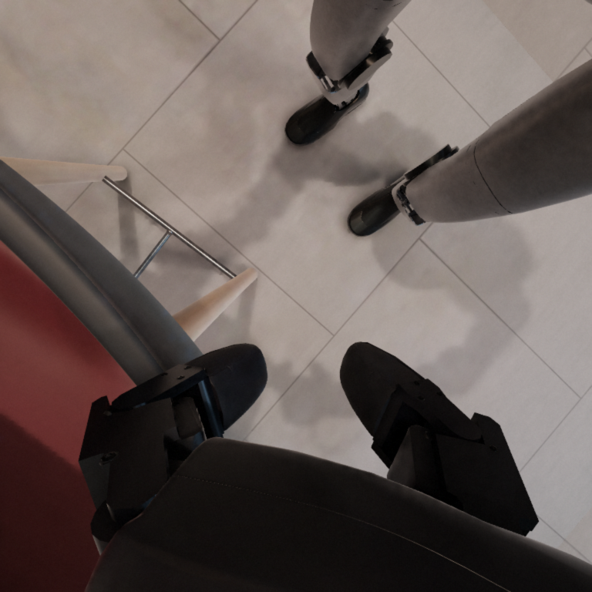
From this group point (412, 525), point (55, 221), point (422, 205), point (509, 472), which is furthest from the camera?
point (422, 205)

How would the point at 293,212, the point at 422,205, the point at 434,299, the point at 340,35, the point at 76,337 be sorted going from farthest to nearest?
the point at 434,299
the point at 293,212
the point at 422,205
the point at 340,35
the point at 76,337

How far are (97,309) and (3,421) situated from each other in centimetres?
25.3

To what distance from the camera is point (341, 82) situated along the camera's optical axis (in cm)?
58.9

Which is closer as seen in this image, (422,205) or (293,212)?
(422,205)

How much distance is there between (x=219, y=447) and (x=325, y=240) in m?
0.899

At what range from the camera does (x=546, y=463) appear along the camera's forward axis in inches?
43.34

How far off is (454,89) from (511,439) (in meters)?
0.852

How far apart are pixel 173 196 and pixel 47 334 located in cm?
64.6

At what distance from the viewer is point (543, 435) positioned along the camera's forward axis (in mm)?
1092

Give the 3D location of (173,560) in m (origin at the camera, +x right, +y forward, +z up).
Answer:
(-0.017, 0.060, -0.037)

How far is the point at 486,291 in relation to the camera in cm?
103.4

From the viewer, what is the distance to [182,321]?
1.273 ft

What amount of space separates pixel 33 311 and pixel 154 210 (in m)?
0.639

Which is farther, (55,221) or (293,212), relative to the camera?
(293,212)

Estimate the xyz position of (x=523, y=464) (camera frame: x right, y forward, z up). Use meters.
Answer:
(0.574, 1.091, -0.425)

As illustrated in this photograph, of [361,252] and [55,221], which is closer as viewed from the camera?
[55,221]

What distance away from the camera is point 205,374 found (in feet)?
0.434

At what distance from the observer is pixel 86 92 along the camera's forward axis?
0.867 meters

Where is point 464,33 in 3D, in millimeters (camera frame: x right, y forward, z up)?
(378, 971, 589)

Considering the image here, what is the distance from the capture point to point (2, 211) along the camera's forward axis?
4.88 inches

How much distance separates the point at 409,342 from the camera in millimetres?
1017

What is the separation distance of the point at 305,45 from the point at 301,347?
652mm
